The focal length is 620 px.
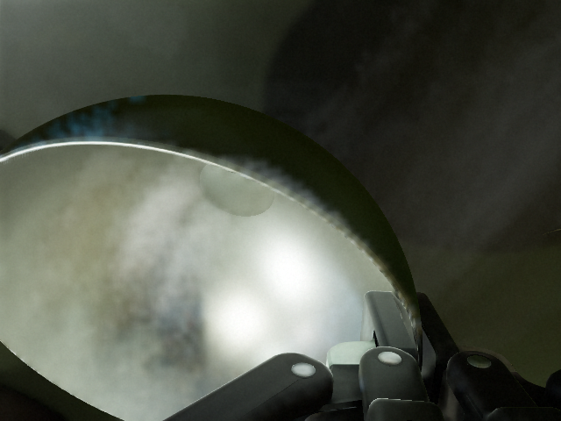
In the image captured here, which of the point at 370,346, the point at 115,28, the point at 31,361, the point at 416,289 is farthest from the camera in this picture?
the point at 416,289

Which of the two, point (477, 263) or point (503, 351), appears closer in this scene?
point (477, 263)

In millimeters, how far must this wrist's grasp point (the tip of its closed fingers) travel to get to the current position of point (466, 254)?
91

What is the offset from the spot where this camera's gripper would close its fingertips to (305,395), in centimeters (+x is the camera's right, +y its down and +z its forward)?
(-2.6, 0.2, -5.9)

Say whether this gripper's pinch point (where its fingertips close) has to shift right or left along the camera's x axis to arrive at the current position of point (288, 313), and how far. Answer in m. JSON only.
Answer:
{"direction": "left", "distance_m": 0.028}

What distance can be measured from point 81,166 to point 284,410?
0.10 meters

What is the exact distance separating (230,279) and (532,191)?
0.372ft

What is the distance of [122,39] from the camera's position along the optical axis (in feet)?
0.71

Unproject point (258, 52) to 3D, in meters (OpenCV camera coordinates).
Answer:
(-0.008, -0.053, 0.209)

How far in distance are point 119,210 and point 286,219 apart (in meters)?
0.05

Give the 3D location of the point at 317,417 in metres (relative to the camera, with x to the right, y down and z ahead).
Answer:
(0.007, 0.039, 0.118)

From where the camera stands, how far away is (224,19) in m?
0.20

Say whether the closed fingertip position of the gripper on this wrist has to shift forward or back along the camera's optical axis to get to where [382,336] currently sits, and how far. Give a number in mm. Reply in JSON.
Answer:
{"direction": "back", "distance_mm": 31}

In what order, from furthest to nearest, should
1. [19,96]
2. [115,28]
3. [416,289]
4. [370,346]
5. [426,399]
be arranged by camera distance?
[416,289] → [19,96] → [115,28] → [370,346] → [426,399]

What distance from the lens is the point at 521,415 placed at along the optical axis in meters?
0.10

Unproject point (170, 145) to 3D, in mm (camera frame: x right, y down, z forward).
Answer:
(-20, -12, 116)

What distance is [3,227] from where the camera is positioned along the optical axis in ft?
0.57

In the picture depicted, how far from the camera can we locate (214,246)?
0.695 feet

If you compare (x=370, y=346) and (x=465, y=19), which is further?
(x=465, y=19)

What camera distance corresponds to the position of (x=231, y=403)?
10.8 cm

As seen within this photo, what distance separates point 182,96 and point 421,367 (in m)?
0.08

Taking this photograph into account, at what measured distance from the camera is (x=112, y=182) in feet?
0.63

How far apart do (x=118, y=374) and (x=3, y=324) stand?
4.2cm

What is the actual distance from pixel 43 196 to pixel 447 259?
159mm

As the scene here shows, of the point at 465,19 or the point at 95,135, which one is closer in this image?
the point at 95,135

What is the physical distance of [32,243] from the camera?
185 millimetres

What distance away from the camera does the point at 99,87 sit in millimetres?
231
